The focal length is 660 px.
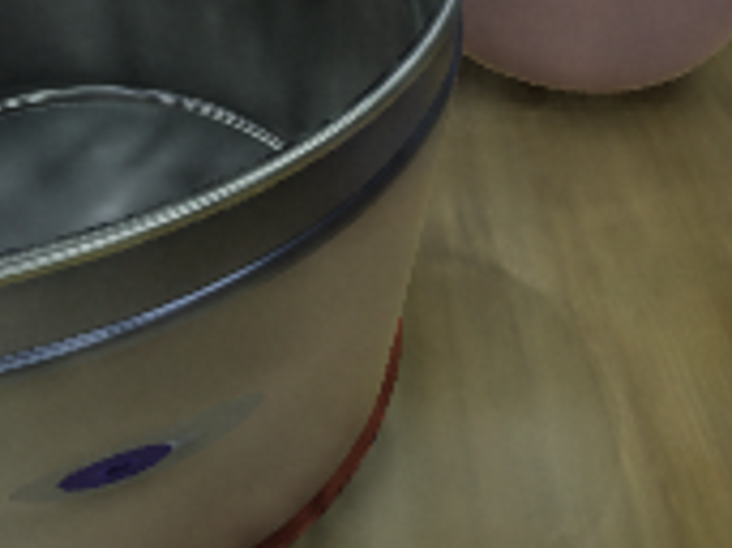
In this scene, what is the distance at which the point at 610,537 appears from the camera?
4.68 inches

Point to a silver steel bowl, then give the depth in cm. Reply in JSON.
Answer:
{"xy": [66, 79], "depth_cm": 14.5}

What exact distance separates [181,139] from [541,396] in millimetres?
94

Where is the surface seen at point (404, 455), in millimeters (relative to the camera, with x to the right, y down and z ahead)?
(9, 38, 126)

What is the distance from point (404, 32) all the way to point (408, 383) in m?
0.072

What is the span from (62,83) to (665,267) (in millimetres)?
147

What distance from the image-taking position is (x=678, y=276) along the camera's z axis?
0.538ft

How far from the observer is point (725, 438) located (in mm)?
135

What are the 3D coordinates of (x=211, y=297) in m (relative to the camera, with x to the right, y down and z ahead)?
(-0.011, 0.002, 0.050)

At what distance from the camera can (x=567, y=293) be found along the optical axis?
0.157 meters

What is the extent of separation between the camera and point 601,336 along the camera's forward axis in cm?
15.0

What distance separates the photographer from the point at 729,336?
0.153 meters

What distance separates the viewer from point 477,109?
20.1 centimetres

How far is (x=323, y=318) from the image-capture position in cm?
6.5
